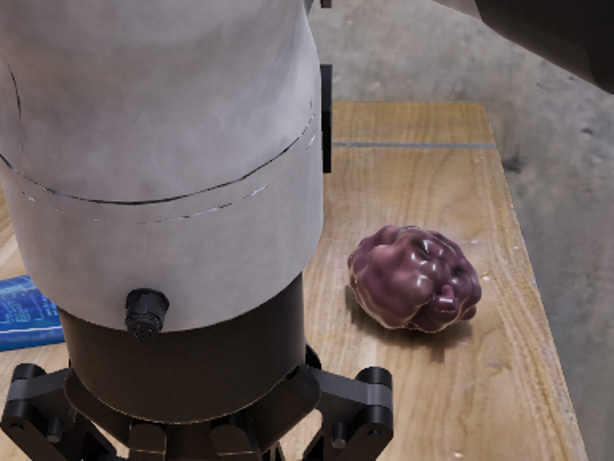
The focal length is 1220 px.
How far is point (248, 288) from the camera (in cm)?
31.8
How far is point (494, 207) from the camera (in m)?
1.026
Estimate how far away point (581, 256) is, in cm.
147.1
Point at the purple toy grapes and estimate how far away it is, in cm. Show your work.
Pixel: (418, 264)
Edge pixels: (410, 329), (417, 227)
Apparent size = √((417 − 410)² + (329 − 227)²) = 102 px
True size ≈ 6.4 cm
Depth = focal length × true size ÷ apparent size = 1220 × 6.4 ÷ 102 = 76.5 cm
